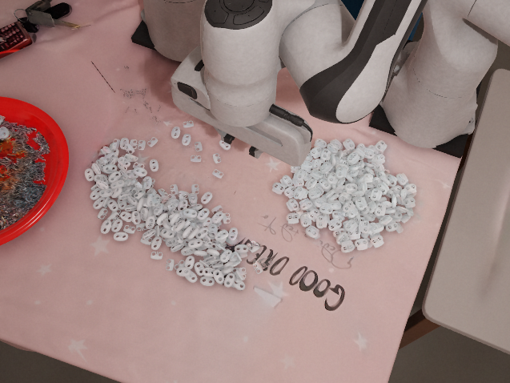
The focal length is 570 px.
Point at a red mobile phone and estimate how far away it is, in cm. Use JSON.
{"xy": [18, 35], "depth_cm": 102.3}
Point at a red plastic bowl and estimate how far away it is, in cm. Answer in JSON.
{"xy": [18, 109], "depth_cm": 94.8}
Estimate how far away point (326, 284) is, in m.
0.886
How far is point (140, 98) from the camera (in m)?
1.003
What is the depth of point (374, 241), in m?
0.919
